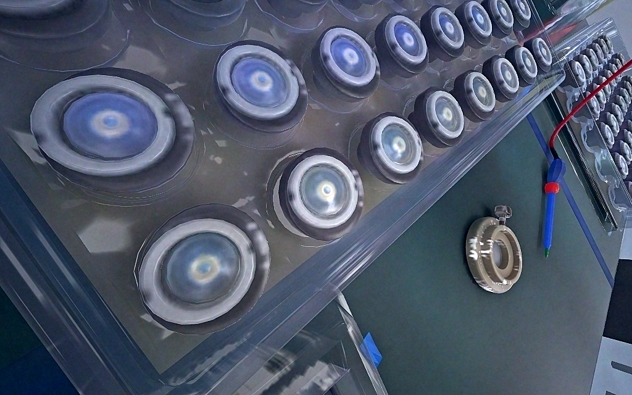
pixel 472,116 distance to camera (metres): 0.143
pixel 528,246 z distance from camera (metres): 0.217
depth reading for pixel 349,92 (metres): 0.098
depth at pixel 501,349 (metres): 0.174
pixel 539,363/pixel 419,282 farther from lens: pixel 539,363
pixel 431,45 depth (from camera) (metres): 0.139
